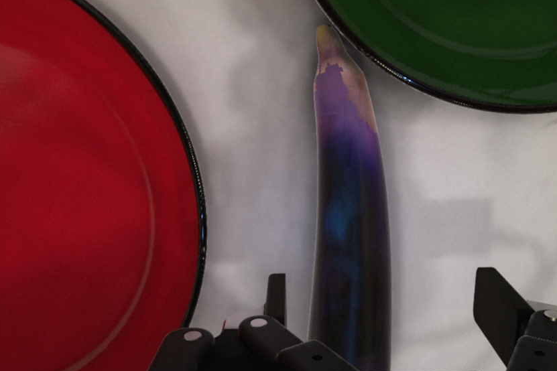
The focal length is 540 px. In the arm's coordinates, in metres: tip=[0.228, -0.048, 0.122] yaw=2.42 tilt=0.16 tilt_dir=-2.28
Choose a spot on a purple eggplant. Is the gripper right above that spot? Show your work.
Purple eggplant: pixel (344, 215)
Going straight down, the gripper lands at: (365, 266)
Gap right in the picture ≈ -0.009 m
Gap up in the picture ≈ 0.023 m
Picture right, in the arm's axes = (cos(yaw), sin(yaw)) = (cos(2.42), sin(2.42)) = (-0.751, 0.661)
Picture up, in the arm's axes = (-sin(yaw), cos(yaw)) = (-0.661, -0.751)
Move = gap right · picture right + gap up · picture up = -0.009 · (-0.751, 0.661) + 0.023 · (-0.661, -0.751) = (-0.008, -0.023) m
Target = tip + move = (0.228, -0.048) + (-0.008, -0.023) = (0.220, -0.071) m
Length of the move = √((-0.008)² + (-0.023)²) = 0.024 m
Lined up (within 0.02 m)? 0.024 ≥ 0.02, so no
